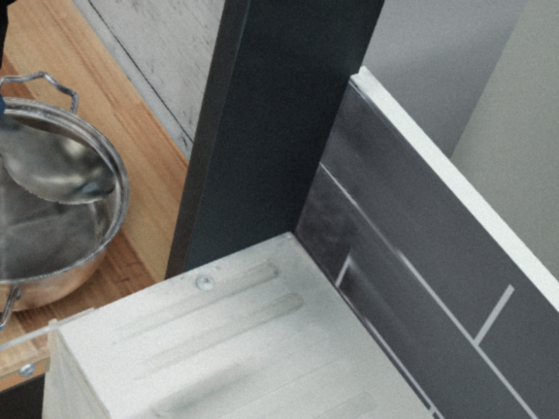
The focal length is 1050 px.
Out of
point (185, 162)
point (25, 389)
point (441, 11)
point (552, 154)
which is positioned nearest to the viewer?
point (25, 389)

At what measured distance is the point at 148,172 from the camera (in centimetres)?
48.4

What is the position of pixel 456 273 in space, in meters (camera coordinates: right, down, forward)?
(0.063, 0.023, 0.371)

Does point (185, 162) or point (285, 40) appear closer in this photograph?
point (285, 40)

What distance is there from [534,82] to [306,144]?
0.697m

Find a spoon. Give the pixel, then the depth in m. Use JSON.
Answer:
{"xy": [27, 155], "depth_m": 0.394}

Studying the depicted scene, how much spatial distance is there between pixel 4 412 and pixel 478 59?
43.52 inches

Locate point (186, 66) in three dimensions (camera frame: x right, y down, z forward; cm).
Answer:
(-4.1, -6.4, 46.5)

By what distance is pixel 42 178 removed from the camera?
0.389 metres

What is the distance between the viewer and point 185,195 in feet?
1.316

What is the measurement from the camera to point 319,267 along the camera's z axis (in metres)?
0.447

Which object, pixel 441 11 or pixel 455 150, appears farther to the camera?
pixel 441 11

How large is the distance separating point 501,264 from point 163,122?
210mm

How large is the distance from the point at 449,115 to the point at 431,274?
3.221 ft

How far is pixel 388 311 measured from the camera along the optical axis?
0.415 m

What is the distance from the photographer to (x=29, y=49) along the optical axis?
51.9 cm

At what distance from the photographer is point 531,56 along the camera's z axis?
3.417 ft

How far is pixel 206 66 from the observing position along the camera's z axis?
1.477ft
